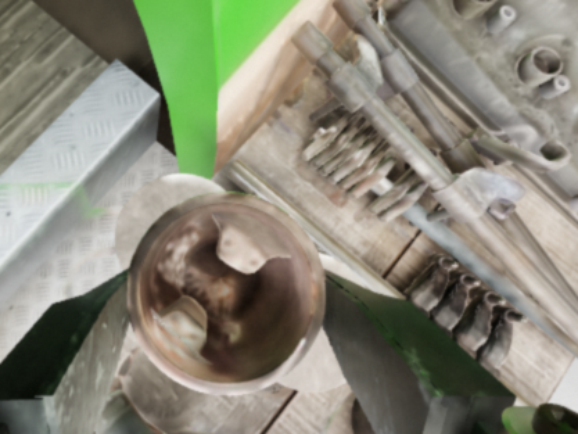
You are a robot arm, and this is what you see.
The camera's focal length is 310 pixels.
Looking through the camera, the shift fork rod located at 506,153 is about 25.4 cm away.
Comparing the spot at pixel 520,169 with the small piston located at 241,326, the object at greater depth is the spot at pixel 520,169.
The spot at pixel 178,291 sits 11.5 cm from the camera.
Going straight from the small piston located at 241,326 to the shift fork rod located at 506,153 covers 22.0 cm.
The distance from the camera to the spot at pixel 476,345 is 25.8 cm.
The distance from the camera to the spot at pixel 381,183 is 26.5 cm.
